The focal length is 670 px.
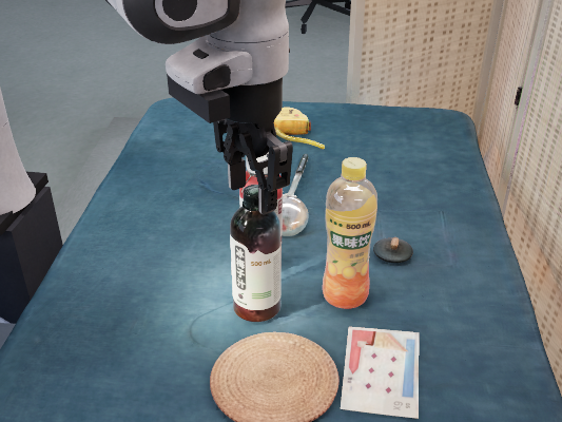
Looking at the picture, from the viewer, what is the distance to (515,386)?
2.665 feet

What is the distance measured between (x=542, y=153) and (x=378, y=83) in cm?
46.8

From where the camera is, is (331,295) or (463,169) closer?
(331,295)

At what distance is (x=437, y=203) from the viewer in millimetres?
1156

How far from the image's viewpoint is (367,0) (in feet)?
4.75

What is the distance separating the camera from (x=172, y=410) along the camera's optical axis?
784 mm

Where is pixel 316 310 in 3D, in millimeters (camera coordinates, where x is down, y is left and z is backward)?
(138, -50, -927)

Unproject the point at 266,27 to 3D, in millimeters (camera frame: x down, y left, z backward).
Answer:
(-185, 15, -677)

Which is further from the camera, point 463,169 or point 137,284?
point 463,169

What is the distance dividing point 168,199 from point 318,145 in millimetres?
332

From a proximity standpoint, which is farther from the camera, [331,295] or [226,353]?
[331,295]

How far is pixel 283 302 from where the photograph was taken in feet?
3.09

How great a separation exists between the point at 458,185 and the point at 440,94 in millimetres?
581

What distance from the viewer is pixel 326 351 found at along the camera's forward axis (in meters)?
0.85

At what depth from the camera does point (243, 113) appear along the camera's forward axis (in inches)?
28.66

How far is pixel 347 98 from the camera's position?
1.55 meters

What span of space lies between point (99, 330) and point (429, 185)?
0.63 meters
